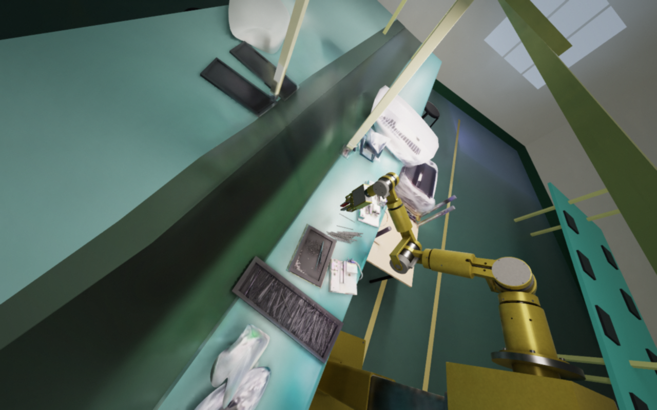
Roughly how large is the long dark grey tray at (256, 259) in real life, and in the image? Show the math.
Actual size ≈ 48.2 cm
Edge pixels: (243, 273), (334, 344)
Size in pixels = sqrt((334 - 243)^2 + (344 - 273)^2) = 115 px
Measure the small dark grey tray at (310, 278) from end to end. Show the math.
Actual size ≈ 25.7 cm
Edge pixels: (303, 279), (324, 233)
Size in pixels = sqrt((324 - 303)^2 + (279 - 233)^2) = 51 px
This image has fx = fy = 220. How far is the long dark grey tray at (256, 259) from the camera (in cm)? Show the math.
Depth = focal length * actual size / size in pixels = 220 * 48.2 / 115 = 92.2 cm
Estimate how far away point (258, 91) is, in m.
1.382
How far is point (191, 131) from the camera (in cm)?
105.9
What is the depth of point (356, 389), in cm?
94.0
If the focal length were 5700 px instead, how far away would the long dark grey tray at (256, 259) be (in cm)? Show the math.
Depth = focal length * actual size / size in pixels = 5700 * 48.2 / 115 = 2389.0 cm
